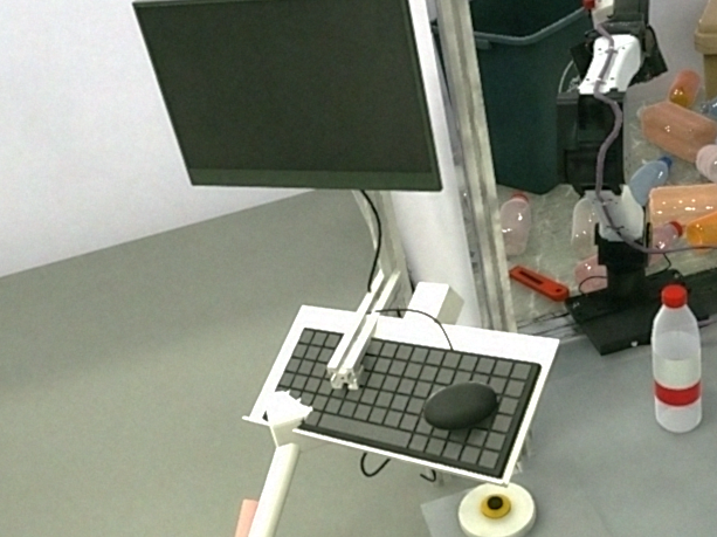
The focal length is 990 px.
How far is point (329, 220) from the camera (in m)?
2.105
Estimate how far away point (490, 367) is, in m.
0.992
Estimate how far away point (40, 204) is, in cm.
210.4
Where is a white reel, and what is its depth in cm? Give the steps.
Position in the image: (497, 508)
Opposite edges: (458, 516), (535, 512)
Size in pixels = sqrt((535 - 458)**2 + (516 - 512)**2) = 77 px
Actual size ~ 10.0 cm
Distance = focal length * actual size / size in pixels = 990 * 10.0 / 77 = 128.6 cm
